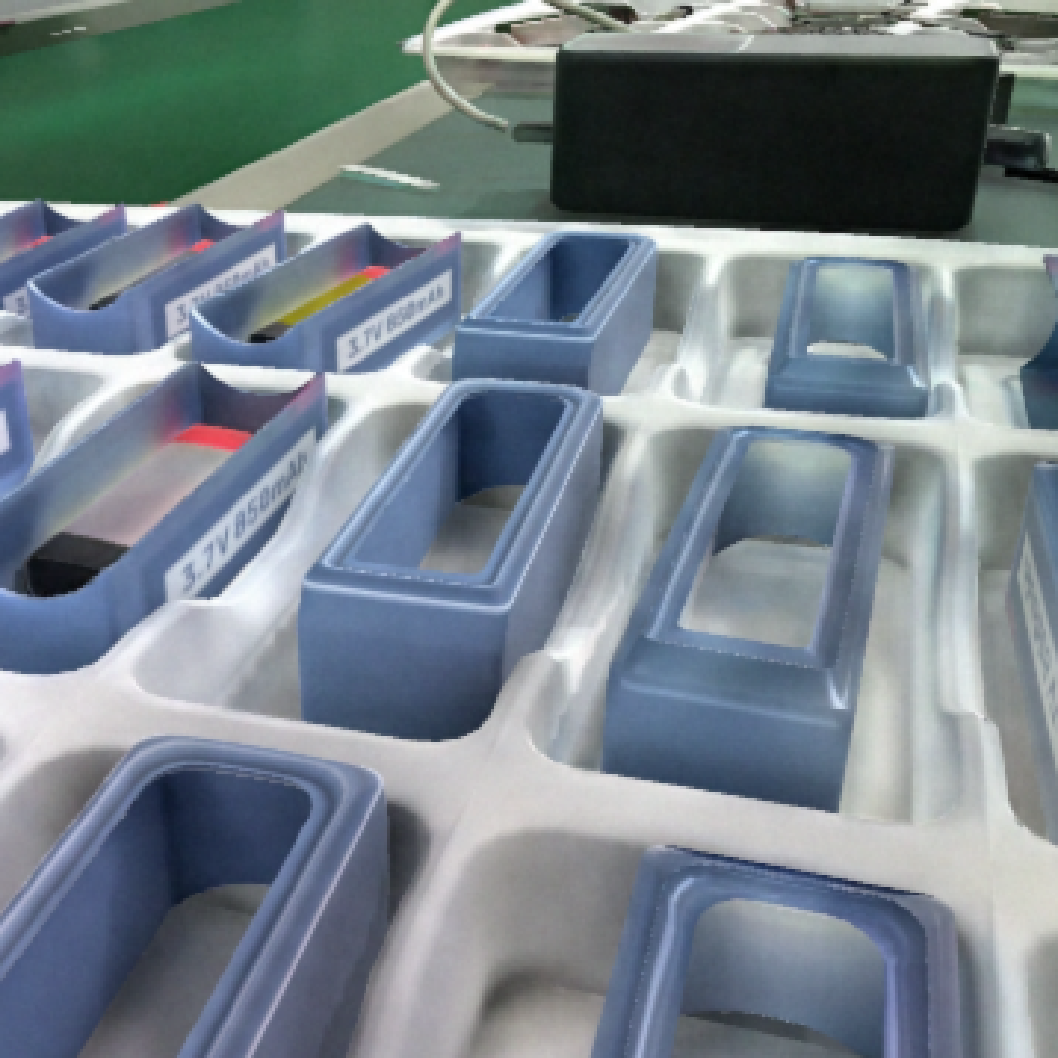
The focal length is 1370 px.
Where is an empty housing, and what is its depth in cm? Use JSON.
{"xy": [672, 725], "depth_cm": 15.0}
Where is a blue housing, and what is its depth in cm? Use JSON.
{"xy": [229, 799], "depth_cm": 14.3}
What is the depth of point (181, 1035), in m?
0.14
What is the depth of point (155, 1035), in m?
0.14
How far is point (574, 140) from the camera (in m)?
0.44
